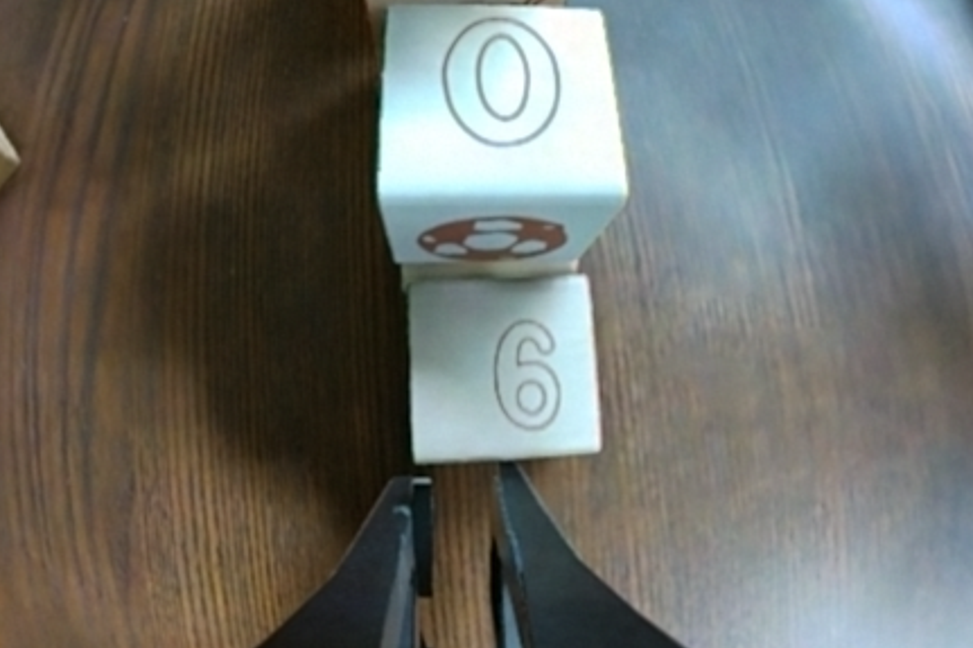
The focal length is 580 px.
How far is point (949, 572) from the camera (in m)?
0.104
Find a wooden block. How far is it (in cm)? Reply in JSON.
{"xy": [495, 84], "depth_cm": 7.1}
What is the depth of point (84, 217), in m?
0.127
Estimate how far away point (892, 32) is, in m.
0.154
